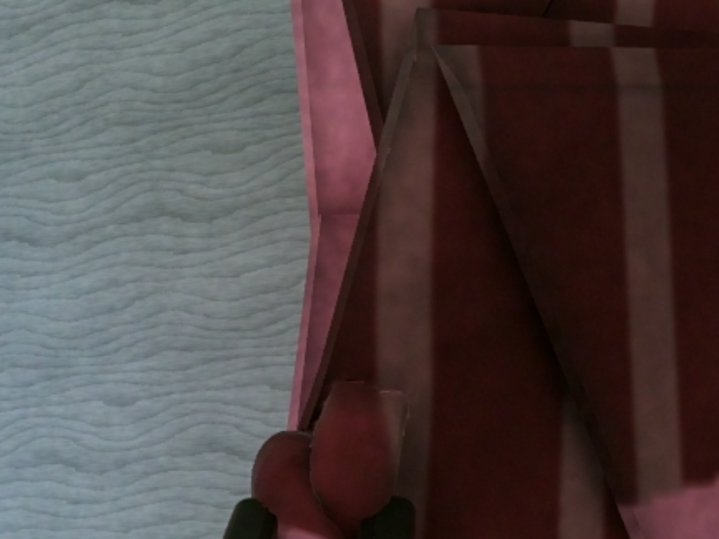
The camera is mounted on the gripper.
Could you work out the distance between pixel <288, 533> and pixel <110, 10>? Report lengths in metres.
About 0.334 metres apart.
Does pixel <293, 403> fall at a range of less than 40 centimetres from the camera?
yep
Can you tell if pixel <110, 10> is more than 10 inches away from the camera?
yep
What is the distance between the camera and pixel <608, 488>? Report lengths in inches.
Its depth is about 6.8 inches.
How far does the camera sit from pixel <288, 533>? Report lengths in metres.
That's 0.151 metres.
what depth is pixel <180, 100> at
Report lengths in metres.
The camera is 0.434 metres from pixel <180, 100>.
